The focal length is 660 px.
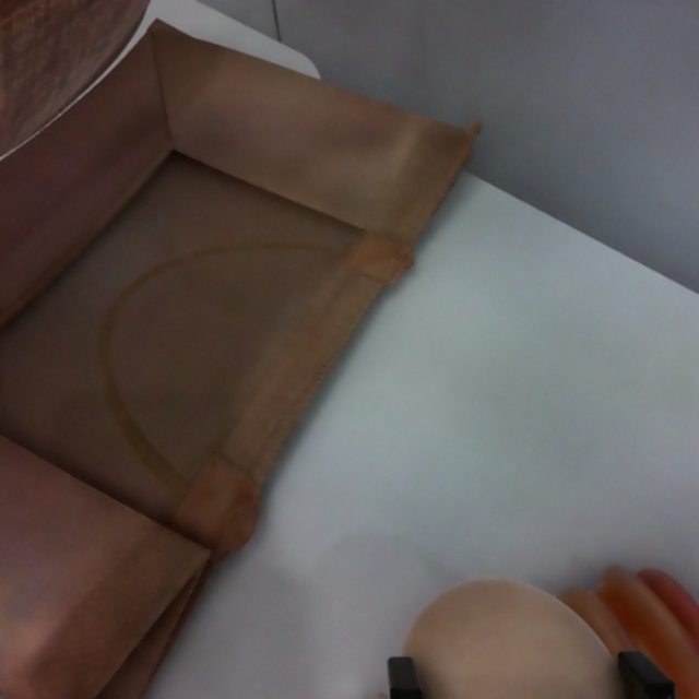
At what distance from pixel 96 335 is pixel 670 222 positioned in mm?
316

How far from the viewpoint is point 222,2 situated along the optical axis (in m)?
0.502

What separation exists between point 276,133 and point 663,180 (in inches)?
8.67

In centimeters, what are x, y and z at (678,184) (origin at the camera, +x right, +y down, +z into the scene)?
(17.0, -8.5, 33.9)

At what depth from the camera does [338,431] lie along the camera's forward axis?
315 millimetres

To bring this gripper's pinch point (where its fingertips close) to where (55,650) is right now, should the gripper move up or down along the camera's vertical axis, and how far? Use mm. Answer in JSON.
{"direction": "down", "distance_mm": 21}

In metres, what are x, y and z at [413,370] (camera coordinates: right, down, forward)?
(0.032, 0.011, 0.330)

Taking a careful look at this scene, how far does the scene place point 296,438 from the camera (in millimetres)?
315

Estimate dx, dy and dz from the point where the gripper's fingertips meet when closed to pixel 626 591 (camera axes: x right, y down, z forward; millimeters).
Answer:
(57, -1, 69)

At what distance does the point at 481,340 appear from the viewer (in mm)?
337

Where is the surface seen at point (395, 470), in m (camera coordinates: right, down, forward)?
(0.021, 0.056, 0.303)

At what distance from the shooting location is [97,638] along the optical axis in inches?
9.66

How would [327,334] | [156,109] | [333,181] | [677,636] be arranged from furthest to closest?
1. [156,109]
2. [333,181]
3. [327,334]
4. [677,636]

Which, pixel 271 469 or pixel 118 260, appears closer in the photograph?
pixel 271 469

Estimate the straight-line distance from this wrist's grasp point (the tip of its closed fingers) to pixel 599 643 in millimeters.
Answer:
25

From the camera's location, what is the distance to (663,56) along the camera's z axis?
0.299 metres

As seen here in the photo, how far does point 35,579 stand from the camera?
26.2 cm

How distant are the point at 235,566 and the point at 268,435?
59 mm

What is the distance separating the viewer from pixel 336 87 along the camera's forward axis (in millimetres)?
400

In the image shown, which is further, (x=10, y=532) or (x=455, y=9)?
(x=455, y=9)

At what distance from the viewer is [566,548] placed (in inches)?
10.98

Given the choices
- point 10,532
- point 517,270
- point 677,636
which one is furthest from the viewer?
point 517,270

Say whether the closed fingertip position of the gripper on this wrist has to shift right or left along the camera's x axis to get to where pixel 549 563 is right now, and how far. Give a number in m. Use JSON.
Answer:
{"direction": "right", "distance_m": 0.040}

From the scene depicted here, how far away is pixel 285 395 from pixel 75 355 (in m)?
0.119

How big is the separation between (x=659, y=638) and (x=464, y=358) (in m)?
0.149

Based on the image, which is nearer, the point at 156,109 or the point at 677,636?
the point at 677,636

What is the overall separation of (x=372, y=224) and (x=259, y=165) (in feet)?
0.276
